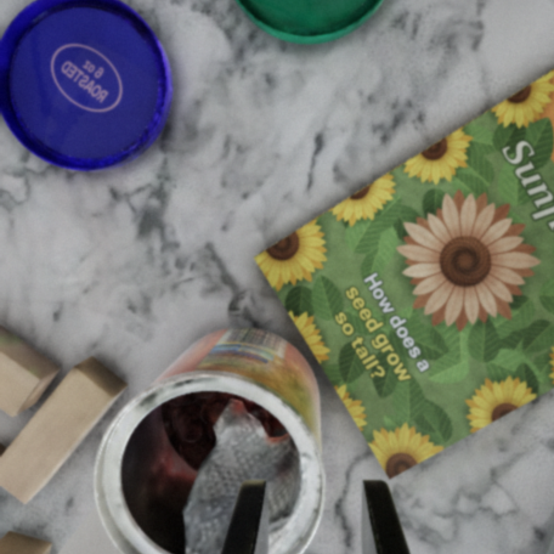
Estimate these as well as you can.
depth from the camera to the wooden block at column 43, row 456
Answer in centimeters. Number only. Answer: 18.0
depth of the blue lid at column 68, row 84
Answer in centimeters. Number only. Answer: 17.8
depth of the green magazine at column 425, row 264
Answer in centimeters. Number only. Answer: 17.6
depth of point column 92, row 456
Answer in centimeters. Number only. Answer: 19.6
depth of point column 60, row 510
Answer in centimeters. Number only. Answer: 19.9
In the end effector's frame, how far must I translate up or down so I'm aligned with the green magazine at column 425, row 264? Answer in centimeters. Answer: 6.1 up
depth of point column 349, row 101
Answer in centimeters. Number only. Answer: 18.2
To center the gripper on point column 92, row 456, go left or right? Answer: left
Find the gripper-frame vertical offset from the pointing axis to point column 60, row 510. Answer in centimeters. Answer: 8.0 down
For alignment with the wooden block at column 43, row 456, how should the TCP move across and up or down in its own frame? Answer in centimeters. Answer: 13.7 left, then 3.7 down
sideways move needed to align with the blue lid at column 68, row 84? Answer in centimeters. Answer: 12.2 left
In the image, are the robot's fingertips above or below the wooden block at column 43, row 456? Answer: below
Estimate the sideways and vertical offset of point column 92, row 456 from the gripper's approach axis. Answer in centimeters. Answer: 12.1 left, then 4.7 down
